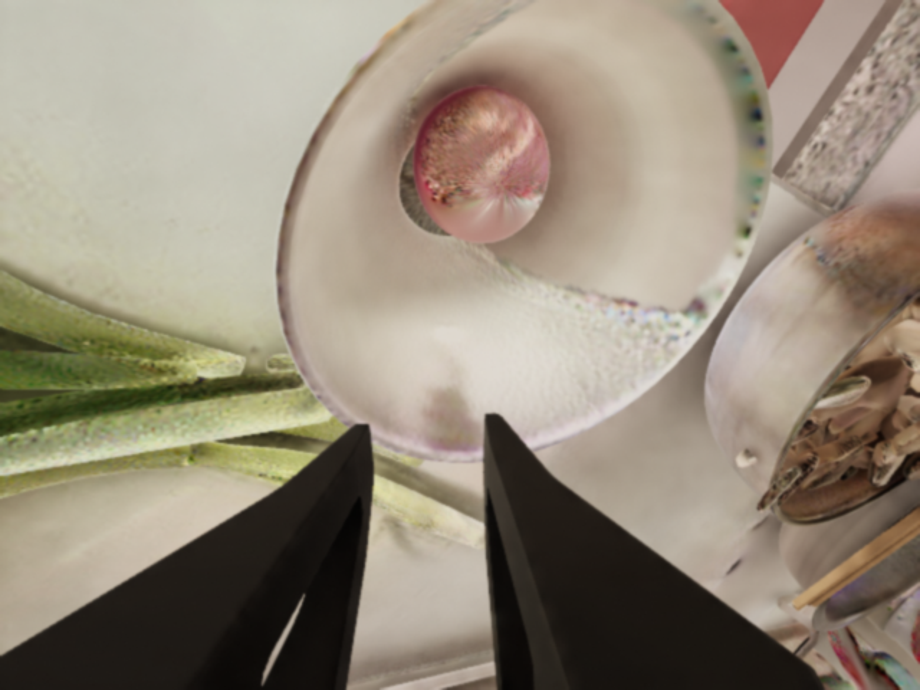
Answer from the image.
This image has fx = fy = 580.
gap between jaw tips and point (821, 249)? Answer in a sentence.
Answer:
From the end effector fingertips to point (821, 249) it is 0.218 m.
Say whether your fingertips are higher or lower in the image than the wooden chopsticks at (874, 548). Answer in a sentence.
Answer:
In the image, the fingertips appear higher than the wooden chopsticks at (874, 548).
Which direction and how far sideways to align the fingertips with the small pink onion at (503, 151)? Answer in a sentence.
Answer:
Relative to the jaws, the side-to-side position of the small pink onion at (503, 151) is 0.019 m right.
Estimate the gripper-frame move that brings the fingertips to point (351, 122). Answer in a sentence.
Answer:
The fingertips will meet point (351, 122) after a gripper-frame move of 0.016 m left, 0.056 m up and 0.036 m forward.
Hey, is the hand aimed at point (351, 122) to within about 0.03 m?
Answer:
No
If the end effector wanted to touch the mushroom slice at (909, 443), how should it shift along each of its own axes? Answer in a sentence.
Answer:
In the gripper frame, the offset from the fingertips to the mushroom slice at (909, 443) is 0.207 m right, 0.092 m down and 0.111 m forward.
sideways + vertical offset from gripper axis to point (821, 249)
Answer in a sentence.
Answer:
The alignment correction needed for point (821, 249) in the gripper frame is 0.162 m right and 0.014 m down.
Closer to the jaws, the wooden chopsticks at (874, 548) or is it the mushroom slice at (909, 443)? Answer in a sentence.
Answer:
Weighing the wooden chopsticks at (874, 548) against the mushroom slice at (909, 443), the one closer to the hand is the mushroom slice.
